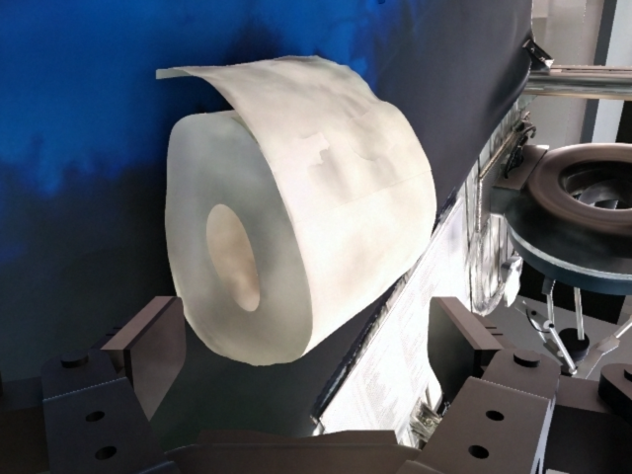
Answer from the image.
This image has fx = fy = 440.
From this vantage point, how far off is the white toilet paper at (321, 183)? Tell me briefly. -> It's roughly 6.7 in from the lens.
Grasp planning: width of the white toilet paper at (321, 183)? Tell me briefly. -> Just about 5.4 in.
